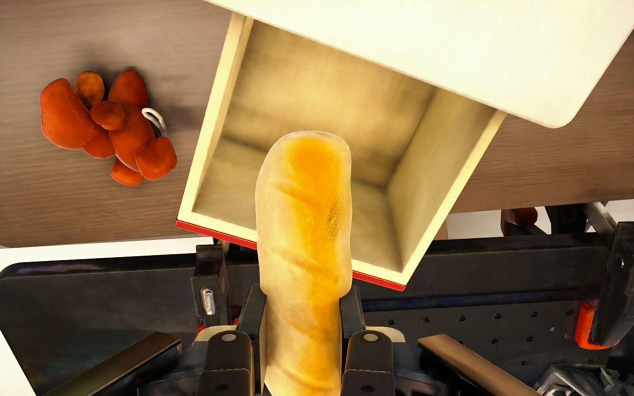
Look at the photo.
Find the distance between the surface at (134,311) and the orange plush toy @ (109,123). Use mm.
My estimate is 166 millimeters.
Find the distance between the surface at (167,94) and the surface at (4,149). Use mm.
My estimate is 114 millimeters.
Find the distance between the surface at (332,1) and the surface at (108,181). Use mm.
My estimate is 223 millimeters.
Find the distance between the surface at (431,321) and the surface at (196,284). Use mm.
My estimate is 170 millimeters.
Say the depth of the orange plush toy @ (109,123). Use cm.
The orange plush toy @ (109,123) sits about 27.5 centimeters away.
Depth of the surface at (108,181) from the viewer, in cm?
I'd estimate 34.1 centimeters.
